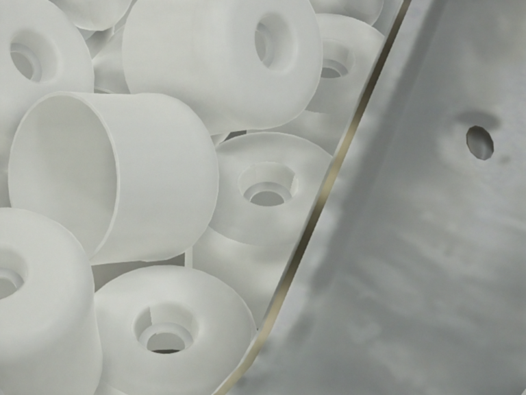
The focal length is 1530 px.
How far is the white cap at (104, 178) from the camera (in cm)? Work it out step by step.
Actual size ≈ 7.2 cm
Edge pixels: (8, 177), (218, 180)
Size in pixels = sqrt((218 - 8)^2 + (180 - 177)^2) = 210 px
Depth = focal length * actual size / size in pixels = 1530 * 7.2 / 210 = 52.5 cm
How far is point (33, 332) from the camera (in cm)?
43.2
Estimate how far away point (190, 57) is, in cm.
51.5
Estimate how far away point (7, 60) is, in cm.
52.1
